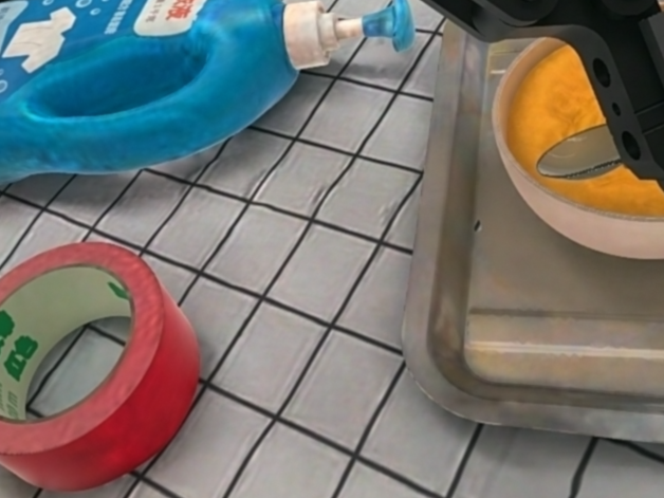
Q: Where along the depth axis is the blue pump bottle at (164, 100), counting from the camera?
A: I'd estimate 38.4 cm.
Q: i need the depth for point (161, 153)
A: I'd say 39.4 cm.
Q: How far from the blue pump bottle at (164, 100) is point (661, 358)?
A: Straight line: 24.9 cm.
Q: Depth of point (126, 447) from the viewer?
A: I'd estimate 31.1 cm.
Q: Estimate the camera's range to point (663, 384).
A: Roughly 29.5 cm.
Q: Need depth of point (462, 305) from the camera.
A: The depth is 33.1 cm.
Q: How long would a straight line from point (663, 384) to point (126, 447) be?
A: About 20.4 cm, straight-line.
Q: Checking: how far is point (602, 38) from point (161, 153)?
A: Best guess: 27.8 cm.
